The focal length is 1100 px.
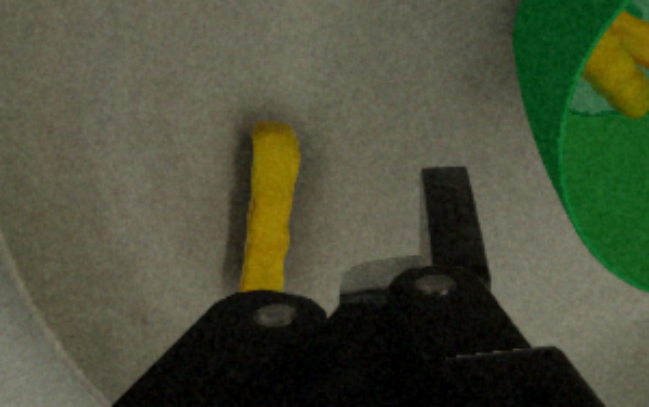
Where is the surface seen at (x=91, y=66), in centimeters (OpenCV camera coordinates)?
(-5.8, -3.4, 27.7)

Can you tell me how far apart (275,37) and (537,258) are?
0.326ft

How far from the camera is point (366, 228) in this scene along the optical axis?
304 millimetres

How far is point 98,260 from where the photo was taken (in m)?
0.291

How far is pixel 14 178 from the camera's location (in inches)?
10.48

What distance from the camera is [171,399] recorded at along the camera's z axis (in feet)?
0.349

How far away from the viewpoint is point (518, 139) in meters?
0.297

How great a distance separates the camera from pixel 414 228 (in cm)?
30.5

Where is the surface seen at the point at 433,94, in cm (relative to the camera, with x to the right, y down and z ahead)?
(2.9, -2.9, 28.9)

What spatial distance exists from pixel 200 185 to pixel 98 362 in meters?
0.053

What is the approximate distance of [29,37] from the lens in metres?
0.262

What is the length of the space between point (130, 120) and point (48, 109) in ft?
0.072

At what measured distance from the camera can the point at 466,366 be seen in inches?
4.00

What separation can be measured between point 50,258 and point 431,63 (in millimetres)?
109

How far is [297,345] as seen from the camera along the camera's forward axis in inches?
4.52

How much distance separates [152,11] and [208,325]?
0.557 feet

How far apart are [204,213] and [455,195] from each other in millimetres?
152

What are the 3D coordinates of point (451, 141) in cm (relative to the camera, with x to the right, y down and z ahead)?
(3.4, -1.7, 29.5)
